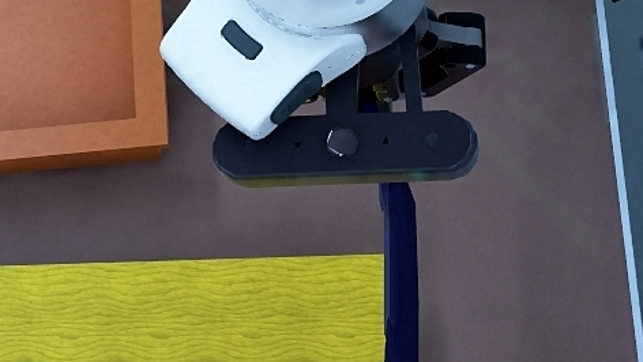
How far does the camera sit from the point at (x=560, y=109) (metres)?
1.86 m
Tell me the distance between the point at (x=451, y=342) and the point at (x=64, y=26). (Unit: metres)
0.38 m
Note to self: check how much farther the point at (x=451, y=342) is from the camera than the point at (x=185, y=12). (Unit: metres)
0.67 m
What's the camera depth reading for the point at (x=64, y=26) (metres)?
1.91 m
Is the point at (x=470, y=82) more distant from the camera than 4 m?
no
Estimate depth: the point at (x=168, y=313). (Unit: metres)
1.76 m
